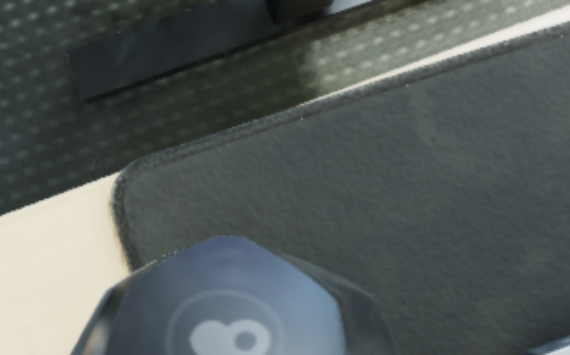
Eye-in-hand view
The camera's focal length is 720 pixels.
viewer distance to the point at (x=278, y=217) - 8.4 inches
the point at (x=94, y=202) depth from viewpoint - 8.4 inches
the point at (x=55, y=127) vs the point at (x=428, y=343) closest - the point at (x=428, y=343)
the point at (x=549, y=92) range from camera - 8.7 inches
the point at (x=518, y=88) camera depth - 8.7 inches
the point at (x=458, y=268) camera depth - 8.4 inches
